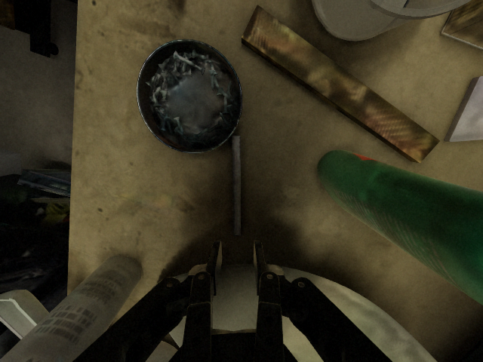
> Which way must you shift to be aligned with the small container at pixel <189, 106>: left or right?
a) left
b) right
a)
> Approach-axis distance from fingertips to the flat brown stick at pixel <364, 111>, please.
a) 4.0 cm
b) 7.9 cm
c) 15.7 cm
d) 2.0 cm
a)
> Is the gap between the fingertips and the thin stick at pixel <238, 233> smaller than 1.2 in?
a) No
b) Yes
a)
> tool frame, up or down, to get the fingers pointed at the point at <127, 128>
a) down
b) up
b)
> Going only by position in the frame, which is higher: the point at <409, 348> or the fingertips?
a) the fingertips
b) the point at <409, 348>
a)
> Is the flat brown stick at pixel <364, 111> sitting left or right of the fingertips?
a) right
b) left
a)
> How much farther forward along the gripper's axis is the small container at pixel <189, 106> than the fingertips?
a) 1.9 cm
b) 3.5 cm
b)
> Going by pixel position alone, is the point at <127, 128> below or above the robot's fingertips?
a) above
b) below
a)
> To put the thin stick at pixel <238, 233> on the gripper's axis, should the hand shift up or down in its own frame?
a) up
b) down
b)
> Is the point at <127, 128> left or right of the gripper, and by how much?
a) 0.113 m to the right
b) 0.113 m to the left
b)
